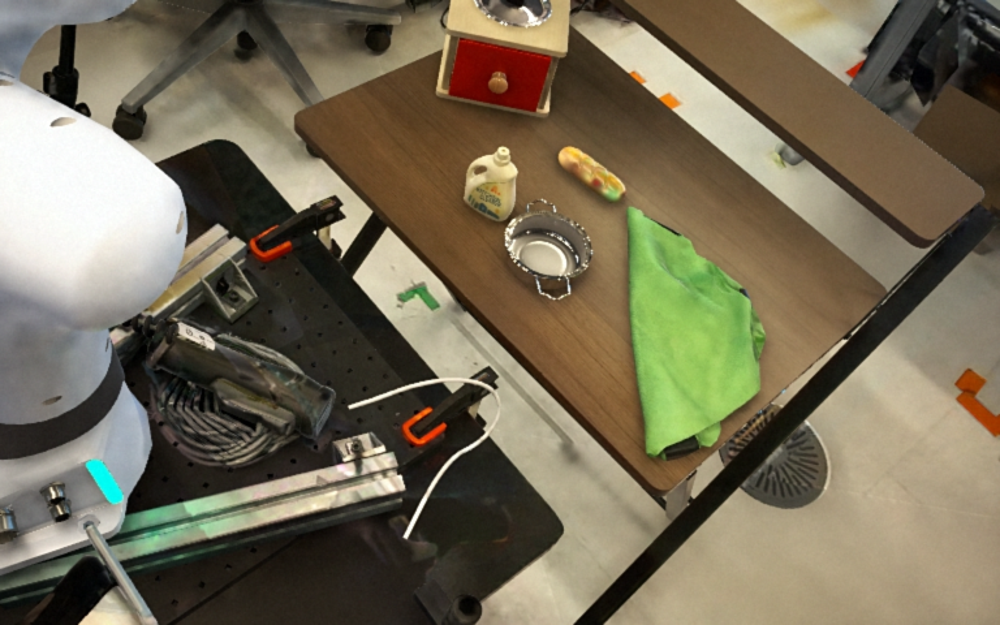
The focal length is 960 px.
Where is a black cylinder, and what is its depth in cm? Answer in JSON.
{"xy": [275, 380], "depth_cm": 87.4}
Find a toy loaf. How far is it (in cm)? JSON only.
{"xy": [582, 163], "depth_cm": 118.2}
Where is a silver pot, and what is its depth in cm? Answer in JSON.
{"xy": [547, 248], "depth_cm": 111.8}
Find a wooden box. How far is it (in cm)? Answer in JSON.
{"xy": [496, 77], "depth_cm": 117.7}
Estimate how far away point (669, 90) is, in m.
2.45
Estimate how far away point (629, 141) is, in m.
1.26
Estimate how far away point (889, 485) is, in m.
1.88
